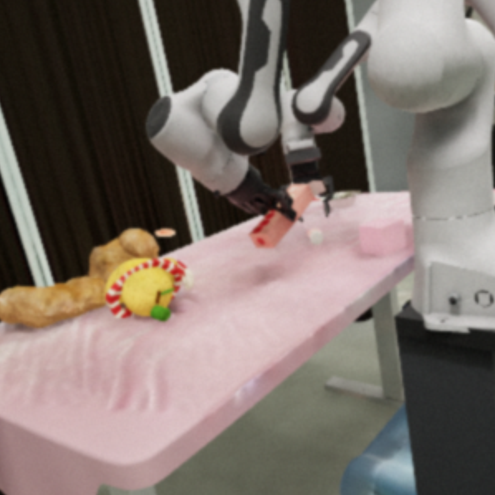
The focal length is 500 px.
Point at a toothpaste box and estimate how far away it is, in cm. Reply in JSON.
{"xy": [277, 227], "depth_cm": 98.3}
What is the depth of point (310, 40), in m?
2.761
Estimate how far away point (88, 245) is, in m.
1.666
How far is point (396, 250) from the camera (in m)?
1.095
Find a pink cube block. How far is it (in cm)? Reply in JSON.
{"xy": [381, 234], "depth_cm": 106.2}
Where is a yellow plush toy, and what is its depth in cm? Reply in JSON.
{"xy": [133, 285], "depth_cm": 91.1}
